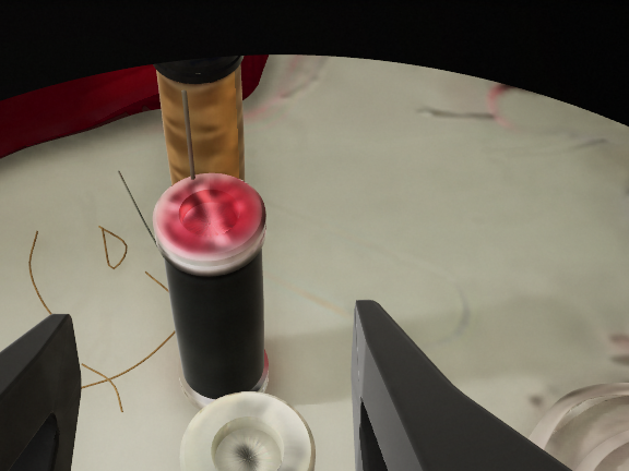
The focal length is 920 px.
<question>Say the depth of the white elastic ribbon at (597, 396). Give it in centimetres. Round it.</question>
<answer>Estimated at 20 centimetres.</answer>
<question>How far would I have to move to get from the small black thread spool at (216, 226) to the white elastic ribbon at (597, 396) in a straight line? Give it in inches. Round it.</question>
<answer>About 4 inches, straight-line.</answer>
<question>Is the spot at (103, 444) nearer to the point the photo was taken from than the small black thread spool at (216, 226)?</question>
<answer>no</answer>
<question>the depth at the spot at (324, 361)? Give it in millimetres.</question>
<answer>It's about 206 millimetres away.</answer>
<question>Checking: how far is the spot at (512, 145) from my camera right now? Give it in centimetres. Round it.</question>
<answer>About 25 centimetres from the camera.</answer>
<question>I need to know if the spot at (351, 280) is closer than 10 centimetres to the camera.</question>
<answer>no</answer>
